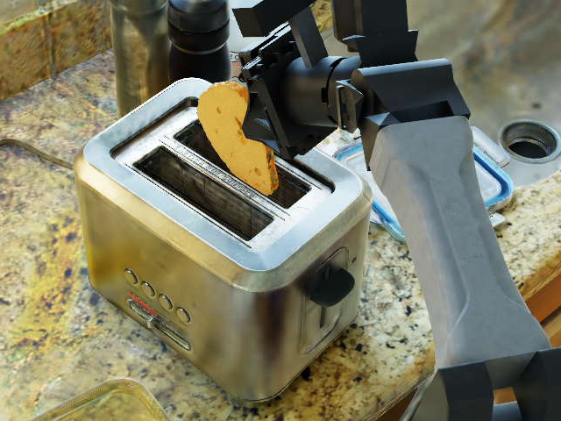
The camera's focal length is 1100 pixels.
Question: What's the distance to point [64, 226] from the camera position (feet)?
Answer: 4.1

Question: What's the depth of the silver bread toaster at [244, 279] in this frame (feet)?
Answer: 3.1

Question: Estimate the distance from the camera to point [34, 107]. Give it in feet.
Answer: 4.6

